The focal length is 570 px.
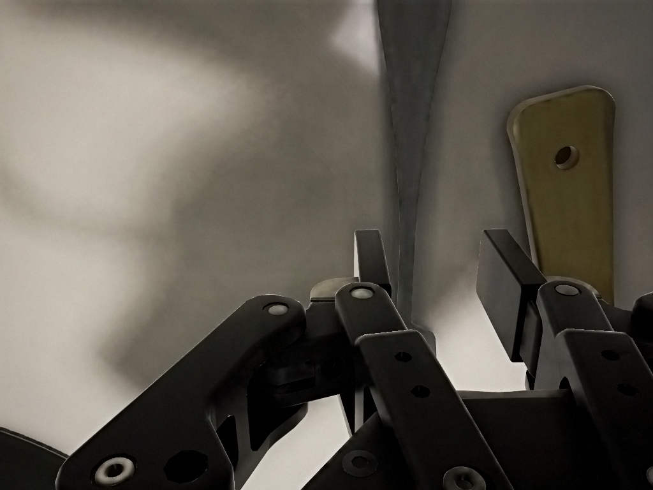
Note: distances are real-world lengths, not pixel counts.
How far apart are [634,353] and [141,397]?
8.2cm

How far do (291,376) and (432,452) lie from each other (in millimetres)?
49

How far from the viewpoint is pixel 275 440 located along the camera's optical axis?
0.387 ft

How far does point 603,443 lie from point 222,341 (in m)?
0.065

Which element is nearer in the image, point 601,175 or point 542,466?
point 542,466

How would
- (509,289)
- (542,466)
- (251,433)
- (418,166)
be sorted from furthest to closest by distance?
(418,166) > (509,289) > (251,433) > (542,466)

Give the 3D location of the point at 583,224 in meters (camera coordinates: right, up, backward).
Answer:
(0.085, 0.007, -0.187)

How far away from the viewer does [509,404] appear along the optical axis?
0.306 feet

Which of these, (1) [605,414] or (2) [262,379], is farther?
(2) [262,379]

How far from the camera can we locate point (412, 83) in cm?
17.2

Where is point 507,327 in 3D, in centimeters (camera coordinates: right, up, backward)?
(4.5, -2.1, -14.2)

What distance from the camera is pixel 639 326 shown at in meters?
0.118

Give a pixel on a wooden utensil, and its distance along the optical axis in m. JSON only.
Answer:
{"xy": [568, 200], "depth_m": 0.184}

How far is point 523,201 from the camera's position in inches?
7.44

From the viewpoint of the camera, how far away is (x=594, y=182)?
7.16 inches

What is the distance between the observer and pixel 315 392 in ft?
0.400

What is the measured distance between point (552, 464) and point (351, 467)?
2.9 centimetres

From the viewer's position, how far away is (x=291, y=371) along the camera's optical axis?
11.8 cm
